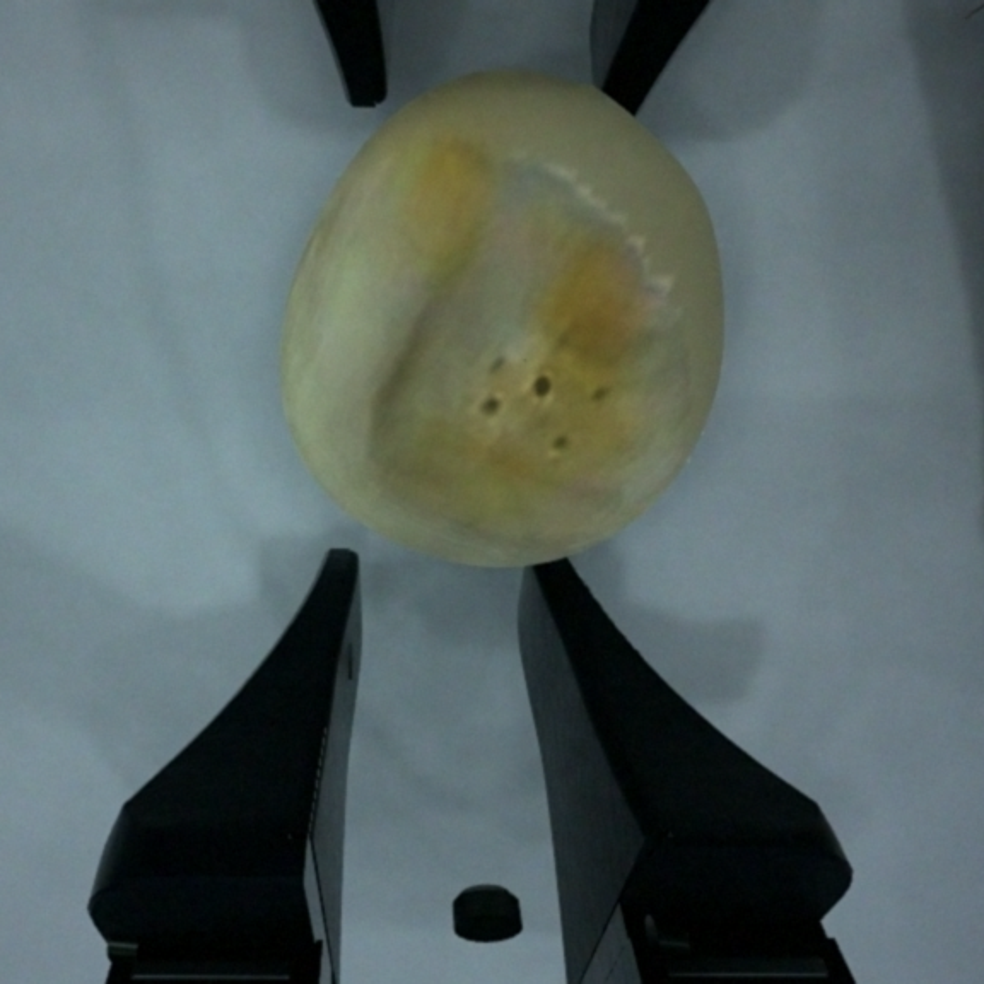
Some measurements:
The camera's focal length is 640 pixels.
1. Is the surface at (376, 41) at a distance of less than 5in from the tips of the gripper fingers? Reply YES or NO.
YES.
2. the surface at (380, 82) less than 3in from the end effector fingertips
Reply YES or NO.
NO.
